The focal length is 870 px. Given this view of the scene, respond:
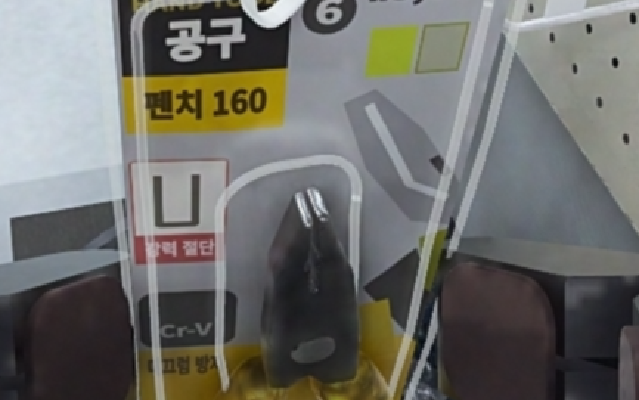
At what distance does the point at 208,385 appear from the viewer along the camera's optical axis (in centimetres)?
21.6

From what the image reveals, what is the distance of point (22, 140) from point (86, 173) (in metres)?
0.192

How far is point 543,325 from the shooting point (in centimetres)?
16.3

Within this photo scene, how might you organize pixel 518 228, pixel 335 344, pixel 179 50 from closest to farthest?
1. pixel 179 50
2. pixel 335 344
3. pixel 518 228

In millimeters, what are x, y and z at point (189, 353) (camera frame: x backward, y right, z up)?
(-205, -31, -36)

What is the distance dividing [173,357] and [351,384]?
4.2cm

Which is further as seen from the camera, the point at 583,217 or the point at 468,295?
the point at 583,217

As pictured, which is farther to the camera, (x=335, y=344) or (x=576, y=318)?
(x=335, y=344)

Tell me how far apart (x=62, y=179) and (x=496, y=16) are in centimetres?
189.8

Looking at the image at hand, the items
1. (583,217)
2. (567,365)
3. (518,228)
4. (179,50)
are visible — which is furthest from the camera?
(518,228)

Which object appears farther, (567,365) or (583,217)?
(583,217)

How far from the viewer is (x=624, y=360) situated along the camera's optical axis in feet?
0.430

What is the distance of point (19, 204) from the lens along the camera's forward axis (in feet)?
6.203

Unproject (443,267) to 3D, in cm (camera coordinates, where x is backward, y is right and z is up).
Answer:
(-19.2, 2.7, -1.5)

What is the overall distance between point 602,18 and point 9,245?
1577 millimetres

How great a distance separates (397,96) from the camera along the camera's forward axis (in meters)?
0.158

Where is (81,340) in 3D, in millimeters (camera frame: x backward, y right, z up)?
(-170, -47, -28)

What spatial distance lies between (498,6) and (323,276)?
0.195 feet

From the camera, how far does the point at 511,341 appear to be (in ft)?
0.562

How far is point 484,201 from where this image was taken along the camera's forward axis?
74.8 cm

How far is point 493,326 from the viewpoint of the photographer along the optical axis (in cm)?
17.6

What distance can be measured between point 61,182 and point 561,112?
62.23 inches

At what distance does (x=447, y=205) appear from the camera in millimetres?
181
